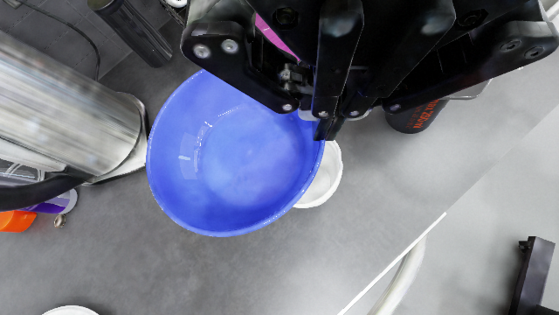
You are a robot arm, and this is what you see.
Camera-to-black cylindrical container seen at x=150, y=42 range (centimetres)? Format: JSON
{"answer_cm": 43}
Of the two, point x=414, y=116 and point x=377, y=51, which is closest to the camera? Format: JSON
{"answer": "point x=377, y=51"}
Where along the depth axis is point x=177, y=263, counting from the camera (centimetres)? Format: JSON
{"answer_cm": 35}
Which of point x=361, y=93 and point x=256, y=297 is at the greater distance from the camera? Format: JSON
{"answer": "point x=256, y=297"}
